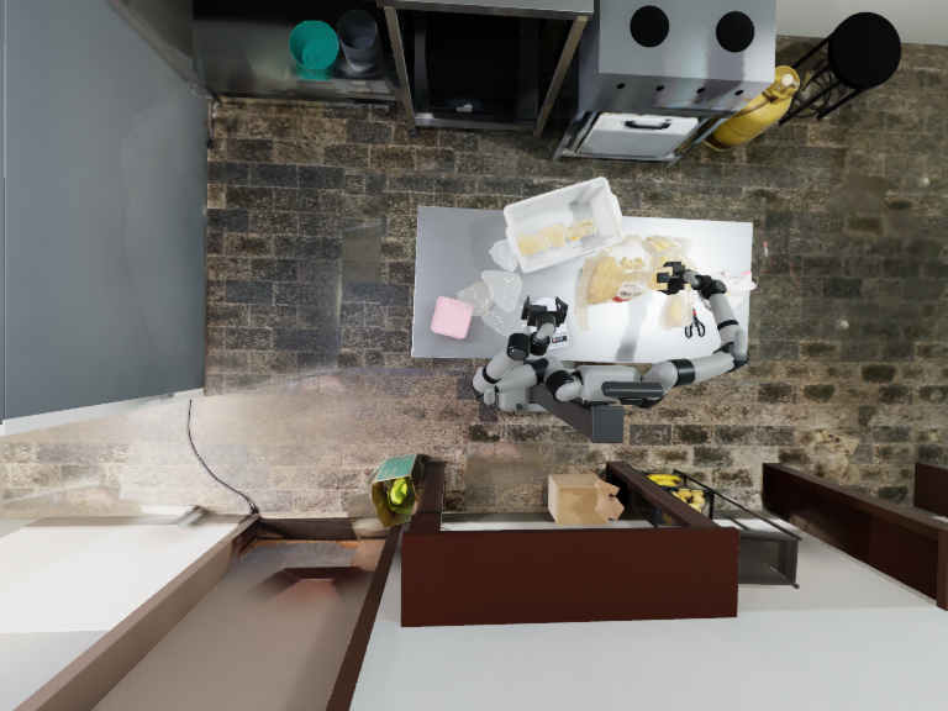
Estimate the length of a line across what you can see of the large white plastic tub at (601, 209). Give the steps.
True span ~ 46.6 cm
Edge pixels: (508, 241), (619, 207)
Apparent span = sqrt((619 - 508)**2 + (241 - 207)**2) = 116 px
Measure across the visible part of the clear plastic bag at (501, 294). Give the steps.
True span ~ 15.5 cm
Edge pixels: (501, 271), (501, 308)
Apparent span = 308 - 271 = 37 px
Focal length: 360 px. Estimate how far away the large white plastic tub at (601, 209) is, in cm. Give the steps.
Distance = focal length * true span / apparent span = 360 * 46.6 / 116 = 144.6 cm
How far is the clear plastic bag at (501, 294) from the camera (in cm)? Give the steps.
Distance = focal length * true span / apparent span = 360 * 15.5 / 37 = 150.8 cm
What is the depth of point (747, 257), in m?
1.64
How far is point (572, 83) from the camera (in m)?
2.26
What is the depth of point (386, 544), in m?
2.04
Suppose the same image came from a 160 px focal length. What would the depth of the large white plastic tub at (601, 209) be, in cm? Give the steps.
Distance = focal length * true span / apparent span = 160 * 46.6 / 116 = 64.3 cm
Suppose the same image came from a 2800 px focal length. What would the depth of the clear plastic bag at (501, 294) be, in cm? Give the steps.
Distance = focal length * true span / apparent span = 2800 * 15.5 / 37 = 1173.0 cm
